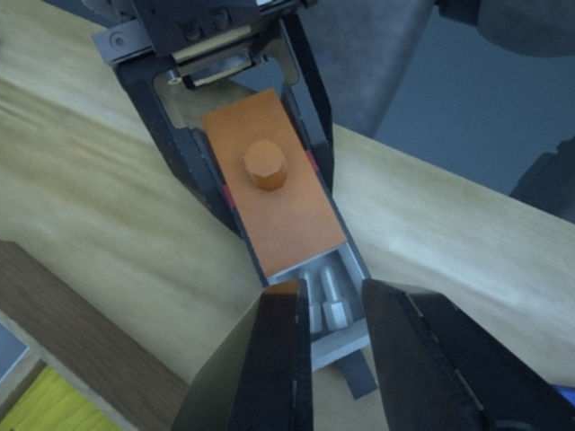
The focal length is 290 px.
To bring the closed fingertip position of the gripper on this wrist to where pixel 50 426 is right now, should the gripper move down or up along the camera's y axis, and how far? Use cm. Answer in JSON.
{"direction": "down", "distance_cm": 4.7}

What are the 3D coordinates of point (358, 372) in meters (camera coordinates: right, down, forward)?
(0.027, 0.059, 0.107)

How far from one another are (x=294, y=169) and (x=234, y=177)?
0.077ft

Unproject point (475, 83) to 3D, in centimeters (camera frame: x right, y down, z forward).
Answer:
(60.1, -42.0, 88.9)

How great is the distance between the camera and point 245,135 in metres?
0.12

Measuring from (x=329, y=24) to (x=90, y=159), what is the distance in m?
0.17

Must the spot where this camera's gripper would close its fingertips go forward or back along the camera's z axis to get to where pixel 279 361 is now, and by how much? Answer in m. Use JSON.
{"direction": "back", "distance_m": 0.046}

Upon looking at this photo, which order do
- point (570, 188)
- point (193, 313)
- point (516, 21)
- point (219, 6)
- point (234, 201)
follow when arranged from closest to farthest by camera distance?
point (219, 6) < point (234, 201) < point (193, 313) < point (516, 21) < point (570, 188)

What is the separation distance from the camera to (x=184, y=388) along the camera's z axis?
12.6 cm

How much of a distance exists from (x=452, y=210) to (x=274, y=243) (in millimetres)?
95

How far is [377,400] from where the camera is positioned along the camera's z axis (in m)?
0.12

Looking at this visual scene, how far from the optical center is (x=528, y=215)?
138mm

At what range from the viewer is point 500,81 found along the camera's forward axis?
88.6 cm

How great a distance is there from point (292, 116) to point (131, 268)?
0.10 metres

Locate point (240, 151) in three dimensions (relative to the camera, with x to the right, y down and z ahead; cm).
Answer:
(-1.8, -2.5, 11.5)

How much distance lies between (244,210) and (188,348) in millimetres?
73

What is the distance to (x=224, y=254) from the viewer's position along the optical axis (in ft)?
0.47

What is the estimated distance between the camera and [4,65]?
17.3 cm

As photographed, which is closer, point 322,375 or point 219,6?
point 219,6

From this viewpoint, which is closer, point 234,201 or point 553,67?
point 234,201

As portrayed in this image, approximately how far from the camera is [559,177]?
21.5 centimetres

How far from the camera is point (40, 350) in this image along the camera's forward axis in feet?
0.32

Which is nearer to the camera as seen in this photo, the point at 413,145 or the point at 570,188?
the point at 570,188

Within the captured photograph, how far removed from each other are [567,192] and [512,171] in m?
0.77

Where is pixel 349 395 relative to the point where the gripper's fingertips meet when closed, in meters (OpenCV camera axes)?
(0.014, 0.059, 0.042)

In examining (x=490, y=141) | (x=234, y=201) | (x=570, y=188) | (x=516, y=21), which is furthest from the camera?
(x=490, y=141)

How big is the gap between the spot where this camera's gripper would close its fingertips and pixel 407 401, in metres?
0.04
